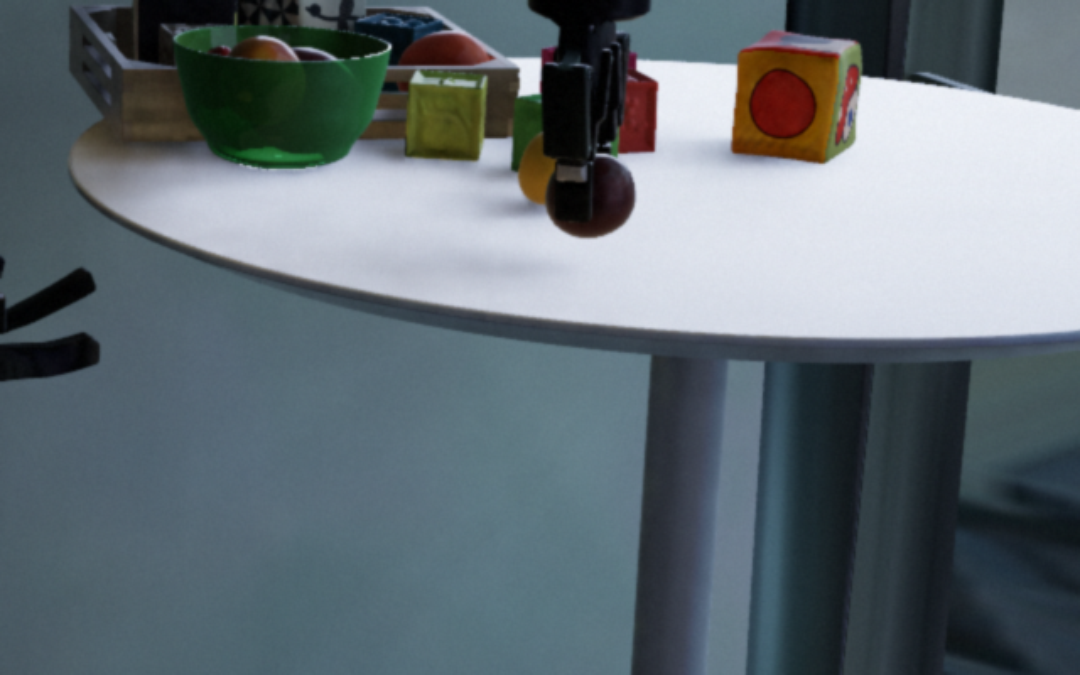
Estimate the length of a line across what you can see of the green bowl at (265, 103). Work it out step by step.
Physical size ≈ 13.4 cm
Edge pixels: (184, 97), (377, 97)
Size in pixels = 377 − 184 = 193 px
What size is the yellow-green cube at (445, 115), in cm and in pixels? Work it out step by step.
Physical size ≈ 5.6 cm
Edge pixels: (406, 113), (484, 118)
Size in pixels = √((484 − 406)² + (118 − 113)²) = 78 px
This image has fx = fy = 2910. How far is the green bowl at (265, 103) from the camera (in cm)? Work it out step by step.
Depth = focal length × physical size ÷ size in pixels = 2910 × 13.4 ÷ 193 = 202.0 cm
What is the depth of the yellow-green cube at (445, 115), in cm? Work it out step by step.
Depth = focal length × physical size ÷ size in pixels = 2910 × 5.6 ÷ 78 = 208.9 cm
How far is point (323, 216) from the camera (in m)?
1.912
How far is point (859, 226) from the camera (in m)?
1.962
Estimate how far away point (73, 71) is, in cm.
234.1
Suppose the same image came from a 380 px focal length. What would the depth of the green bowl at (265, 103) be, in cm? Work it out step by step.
Depth = focal length × physical size ÷ size in pixels = 380 × 13.4 ÷ 193 = 26.4 cm
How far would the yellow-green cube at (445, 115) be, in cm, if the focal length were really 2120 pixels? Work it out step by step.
Depth = focal length × physical size ÷ size in pixels = 2120 × 5.6 ÷ 78 = 152.2 cm
